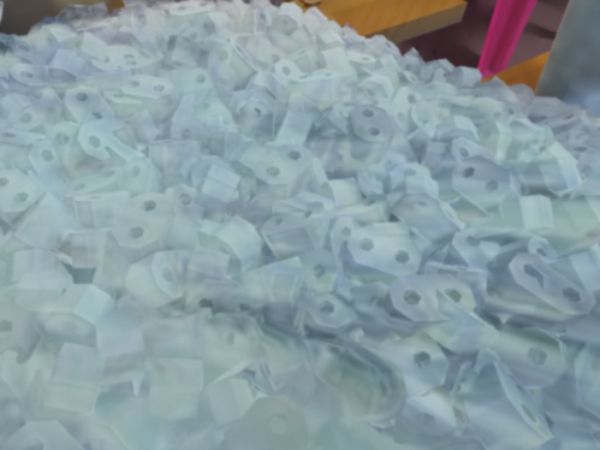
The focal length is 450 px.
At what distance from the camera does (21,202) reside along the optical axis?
10.8cm

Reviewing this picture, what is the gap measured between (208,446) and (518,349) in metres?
0.061

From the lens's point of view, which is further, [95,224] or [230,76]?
[230,76]

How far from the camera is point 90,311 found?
85 mm

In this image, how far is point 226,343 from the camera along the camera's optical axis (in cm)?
9.1

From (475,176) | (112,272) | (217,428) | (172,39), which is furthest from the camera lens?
(172,39)

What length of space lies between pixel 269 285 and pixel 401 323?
28 mm

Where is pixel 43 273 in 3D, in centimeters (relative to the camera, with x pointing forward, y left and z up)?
(9.2, 5.4, -1.0)

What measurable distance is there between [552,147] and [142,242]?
0.366 feet

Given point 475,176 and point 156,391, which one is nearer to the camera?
point 156,391

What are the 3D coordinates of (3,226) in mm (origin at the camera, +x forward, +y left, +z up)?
(133, 91, -1)

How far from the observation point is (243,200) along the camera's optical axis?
123 mm

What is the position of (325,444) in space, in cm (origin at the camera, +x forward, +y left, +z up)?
(8.2, -0.4, -4.0)

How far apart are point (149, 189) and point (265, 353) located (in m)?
0.056

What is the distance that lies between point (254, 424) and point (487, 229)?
0.247 ft

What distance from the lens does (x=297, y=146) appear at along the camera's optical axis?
12.2cm

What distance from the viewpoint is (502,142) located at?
0.140 metres

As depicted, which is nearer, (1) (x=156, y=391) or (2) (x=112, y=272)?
(1) (x=156, y=391)

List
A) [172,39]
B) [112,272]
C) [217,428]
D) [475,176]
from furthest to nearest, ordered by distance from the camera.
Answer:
[172,39]
[475,176]
[112,272]
[217,428]

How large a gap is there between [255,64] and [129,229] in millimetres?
88

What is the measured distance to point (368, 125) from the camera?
0.423 feet

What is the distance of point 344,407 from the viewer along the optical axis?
0.282ft

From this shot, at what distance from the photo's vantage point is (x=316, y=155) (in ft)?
0.446
